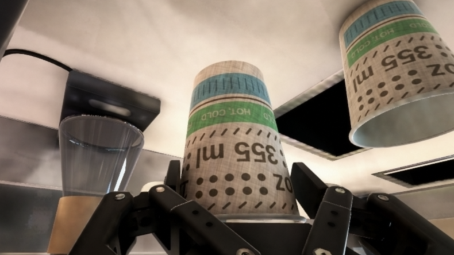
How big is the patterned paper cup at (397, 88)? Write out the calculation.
Real size ≈ 13.1 cm
Opposite edges: (342, 25), (438, 136)
Size in the image = √((438 - 342)² + (136 - 25)²) = 147 px
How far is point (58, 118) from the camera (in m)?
0.387
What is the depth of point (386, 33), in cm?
18.7
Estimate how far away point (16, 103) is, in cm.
35.0
